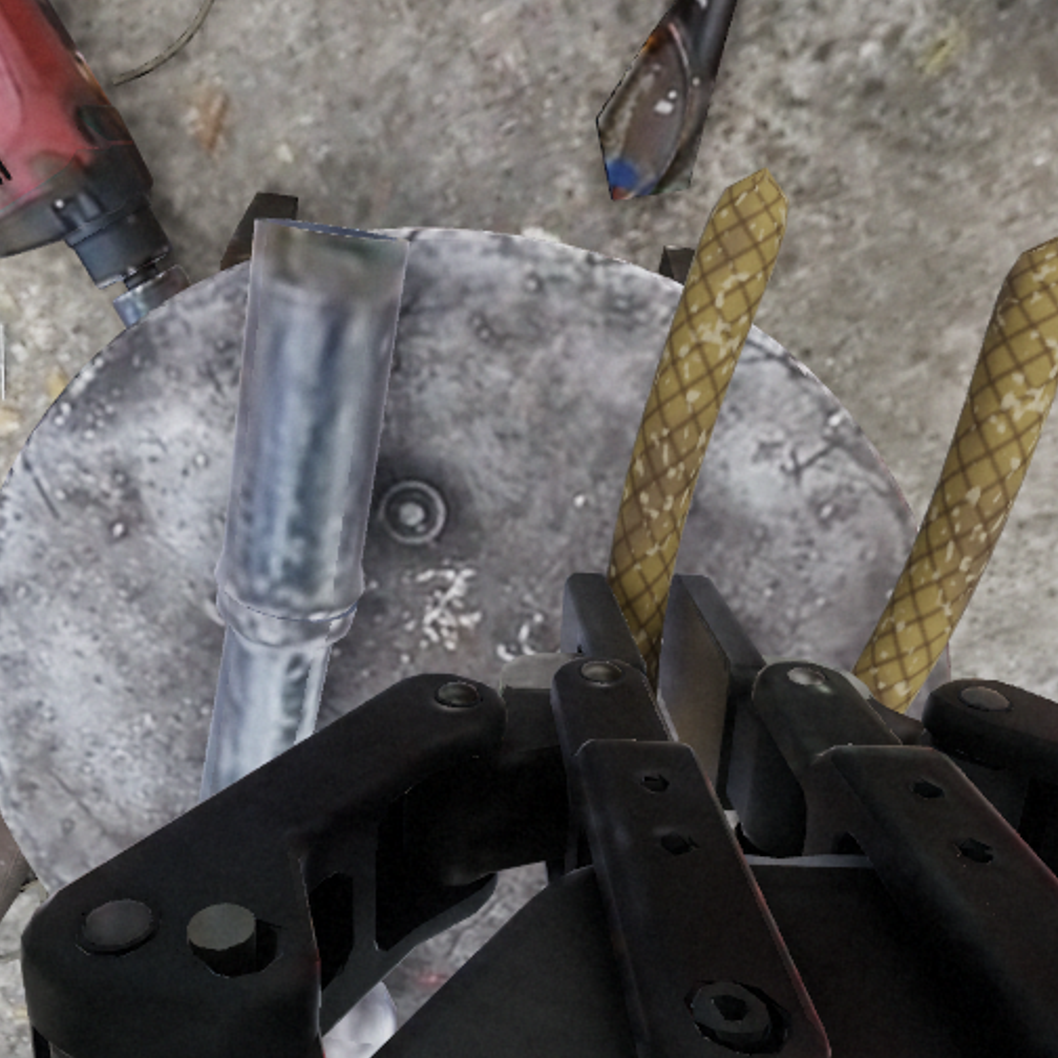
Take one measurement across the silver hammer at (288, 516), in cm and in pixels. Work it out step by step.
True size: about 2.8 cm
Edge pixels: (226, 509), (367, 525)
Size in pixels = sqrt((367 - 226)^2 + (525 - 509)^2) = 142 px
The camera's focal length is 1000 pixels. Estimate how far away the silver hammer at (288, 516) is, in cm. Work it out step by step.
Depth = focal length * true size / size in pixels = 1000 * 2.8 / 142 = 19.7 cm
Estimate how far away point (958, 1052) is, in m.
0.071
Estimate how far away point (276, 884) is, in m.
0.084
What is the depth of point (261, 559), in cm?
19.8
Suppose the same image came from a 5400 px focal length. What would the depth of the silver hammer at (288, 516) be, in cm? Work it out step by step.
Depth = focal length * true size / size in pixels = 5400 * 2.8 / 142 = 106.5 cm
